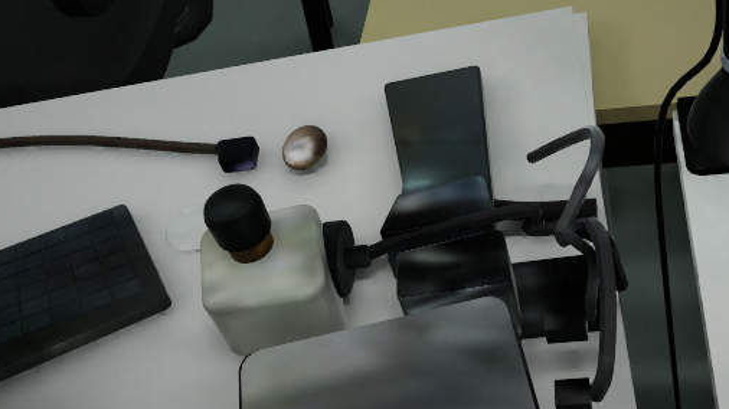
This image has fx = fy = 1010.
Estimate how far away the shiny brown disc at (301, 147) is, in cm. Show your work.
True size ≈ 3.0 cm
Edge pixels: (282, 147), (326, 147)
Size in the image = 326 - 282 = 44 px
Depth = focal length · true size / size in the image = 1010 · 3.0 / 44 = 68.9 cm
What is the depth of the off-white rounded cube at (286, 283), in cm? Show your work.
True size ≈ 8.7 cm
Edge pixels: (200, 256), (342, 301)
Size in the image = √((342 - 200)² + (301 - 256)²) = 149 px
Depth = focal length · true size / size in the image = 1010 · 8.7 / 149 = 59.0 cm
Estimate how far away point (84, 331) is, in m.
0.617
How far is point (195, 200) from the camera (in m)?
0.697
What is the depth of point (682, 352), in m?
1.391
